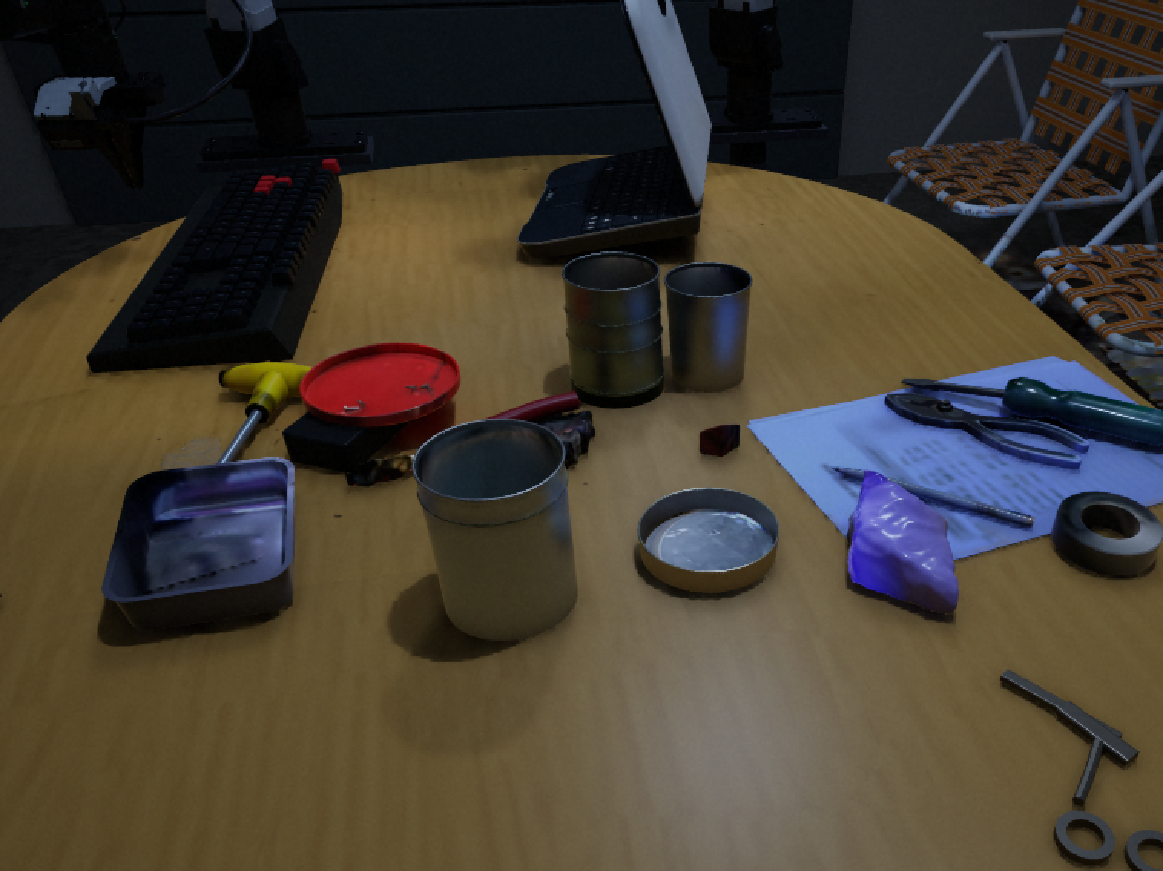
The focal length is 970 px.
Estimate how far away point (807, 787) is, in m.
0.495
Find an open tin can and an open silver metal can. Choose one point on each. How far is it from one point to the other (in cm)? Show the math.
Open tin can: pixel (631, 299), depth ≈ 73.5 cm
Open silver metal can: pixel (500, 491), depth ≈ 60.3 cm
Offset in the image plane ≈ 17.2 cm
Depth offset = 73.5 − 60.3 = 13.2 cm
Distance = √(offset in the image plane² + depth offset²) = √(17.2² + 13.2²) = 21.7 cm
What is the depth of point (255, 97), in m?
1.200
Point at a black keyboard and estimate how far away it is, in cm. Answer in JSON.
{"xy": [207, 313], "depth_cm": 83.1}
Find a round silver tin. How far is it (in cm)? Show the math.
Position in the image: (683, 539)
Opposite edges: (640, 540), (777, 540)
Size in pixels = 777 − 640 = 137 px
Real size ≈ 9.2 cm
Depth = focal length × real size ÷ size in pixels = 970 × 9.2 ÷ 137 = 65.1 cm
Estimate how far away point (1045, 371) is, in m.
0.841
